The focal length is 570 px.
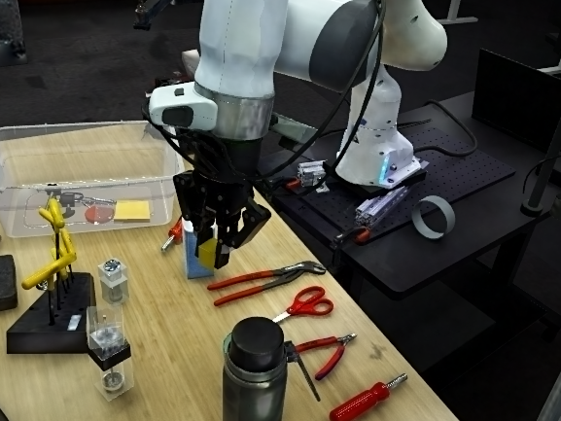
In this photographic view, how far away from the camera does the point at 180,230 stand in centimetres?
120.9

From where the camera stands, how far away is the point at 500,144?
5.737 feet

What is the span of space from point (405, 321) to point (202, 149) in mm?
1452

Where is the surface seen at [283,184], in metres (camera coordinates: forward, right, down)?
(1.431, 0.007, -0.065)

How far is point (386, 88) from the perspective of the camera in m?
1.253

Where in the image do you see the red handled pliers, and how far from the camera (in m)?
(285, 272), 1.144 m

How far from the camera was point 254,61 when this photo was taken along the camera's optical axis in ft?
1.878

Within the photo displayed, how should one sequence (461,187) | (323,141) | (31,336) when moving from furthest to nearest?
(323,141)
(461,187)
(31,336)

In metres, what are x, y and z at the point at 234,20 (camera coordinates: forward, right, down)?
(0.550, -0.044, -0.181)

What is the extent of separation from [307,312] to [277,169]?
0.504 meters

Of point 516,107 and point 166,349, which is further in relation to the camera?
point 516,107

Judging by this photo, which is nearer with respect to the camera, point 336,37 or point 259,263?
point 336,37

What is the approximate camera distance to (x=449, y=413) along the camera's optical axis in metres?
0.902

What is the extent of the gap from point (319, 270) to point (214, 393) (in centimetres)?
35.5

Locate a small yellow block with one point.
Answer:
[209,258]

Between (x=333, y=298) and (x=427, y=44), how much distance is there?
0.536m

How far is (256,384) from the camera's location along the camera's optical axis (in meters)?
0.688

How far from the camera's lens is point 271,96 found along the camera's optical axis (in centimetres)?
61.2

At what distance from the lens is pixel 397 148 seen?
1348 millimetres
